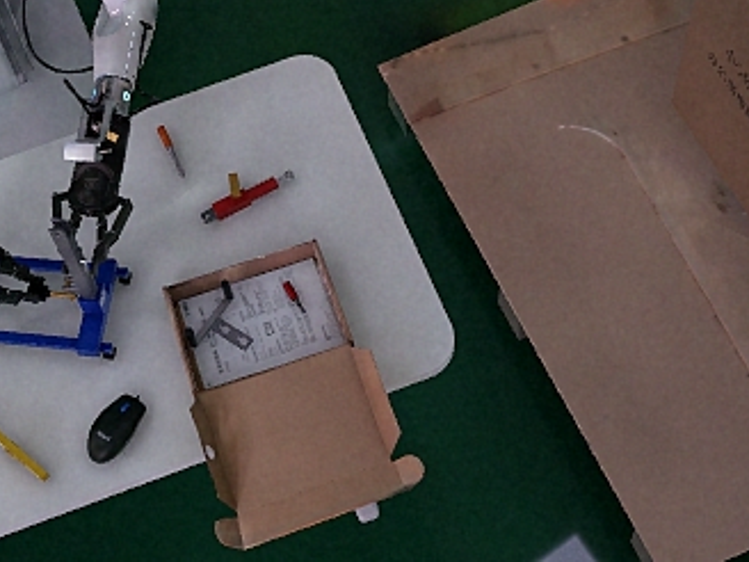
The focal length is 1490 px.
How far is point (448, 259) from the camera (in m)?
3.067
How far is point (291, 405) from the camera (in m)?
2.110
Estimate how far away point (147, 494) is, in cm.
288.2
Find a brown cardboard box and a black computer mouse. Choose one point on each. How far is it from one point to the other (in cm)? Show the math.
Brown cardboard box: pixel (261, 442), depth ≈ 209.5 cm
Black computer mouse: pixel (110, 437), depth ≈ 212.3 cm
Difference across the image ≈ 21.5 cm
Depth difference = 212.3 − 209.5 = 2.8 cm
Total distance = √(difference across the image² + depth difference²) = √(21.5² + 2.8²) = 21.7 cm
